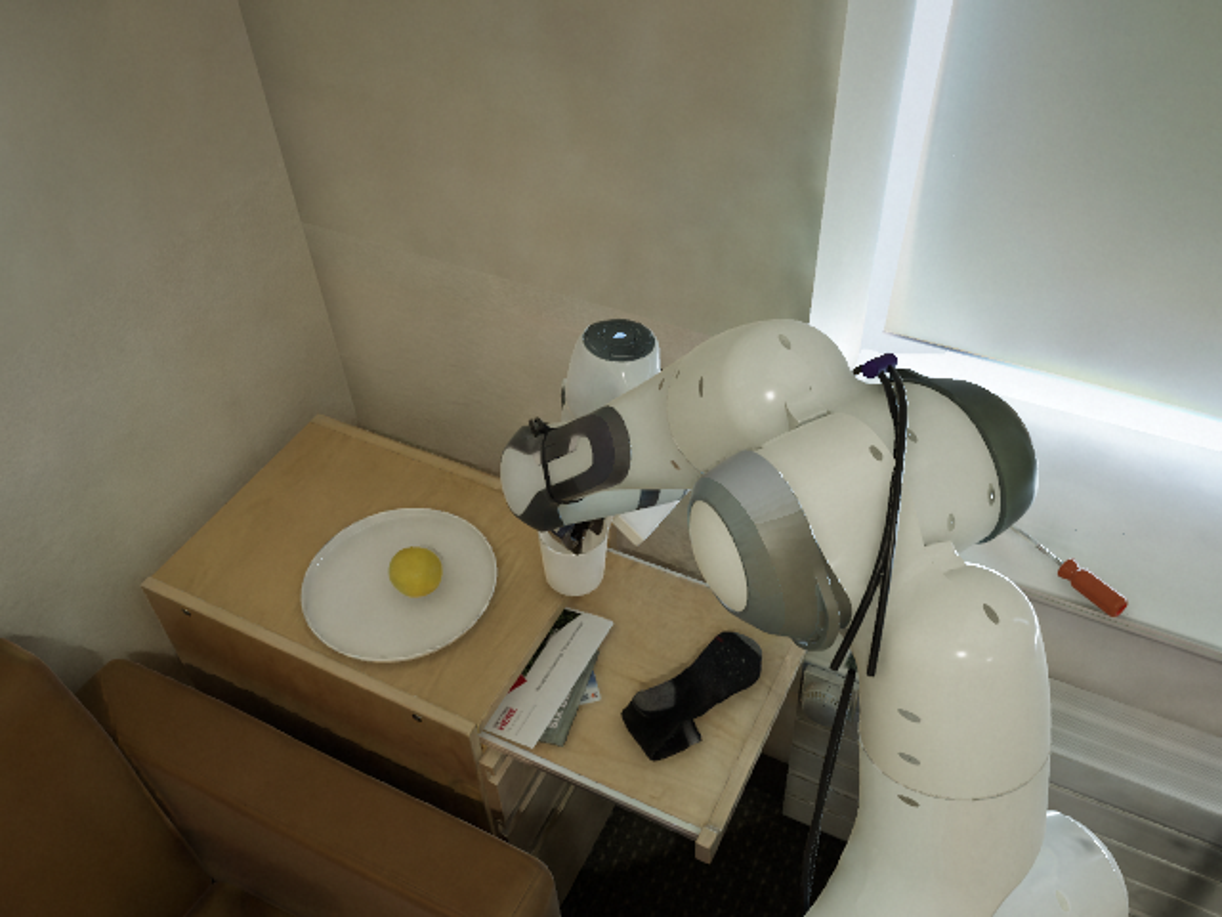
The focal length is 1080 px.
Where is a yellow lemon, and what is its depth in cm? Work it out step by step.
Position in the image: (415, 579)
Endpoints: (397, 553), (434, 590)
Apparent size = sqrt((434 - 397)^2 + (590 - 553)^2) = 52 px
True size ≈ 7.1 cm
Distance from the camera = focal length * true size / apparent size = 1080 * 7.1 / 52 = 147.5 cm
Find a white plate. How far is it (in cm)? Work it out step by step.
Position in the image: (352, 600)
Endpoints: (301, 585), (495, 585)
Apparent size = 495 - 301 = 194 px
True size ≈ 27.1 cm
Distance from the camera = focal length * true size / apparent size = 1080 * 27.1 / 194 = 150.9 cm
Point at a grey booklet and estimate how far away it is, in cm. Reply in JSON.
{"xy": [554, 728], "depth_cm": 137.3}
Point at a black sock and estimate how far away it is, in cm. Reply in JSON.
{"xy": [695, 686], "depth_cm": 134.1}
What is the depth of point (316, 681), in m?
1.45
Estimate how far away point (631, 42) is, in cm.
118.4
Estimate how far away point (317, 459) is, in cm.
170.1
